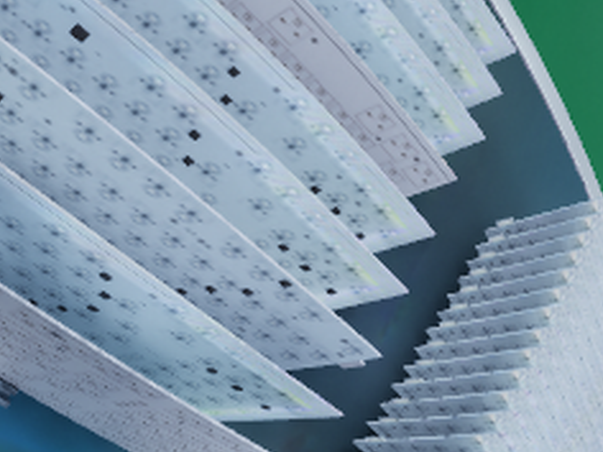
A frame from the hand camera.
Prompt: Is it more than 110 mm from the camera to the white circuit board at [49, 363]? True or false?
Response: true

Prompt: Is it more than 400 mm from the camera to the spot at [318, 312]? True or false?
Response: false

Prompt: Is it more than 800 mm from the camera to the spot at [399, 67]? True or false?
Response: false

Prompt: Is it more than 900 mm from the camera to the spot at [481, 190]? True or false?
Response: false

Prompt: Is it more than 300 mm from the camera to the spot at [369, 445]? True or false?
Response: true

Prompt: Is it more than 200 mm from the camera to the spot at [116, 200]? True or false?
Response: true

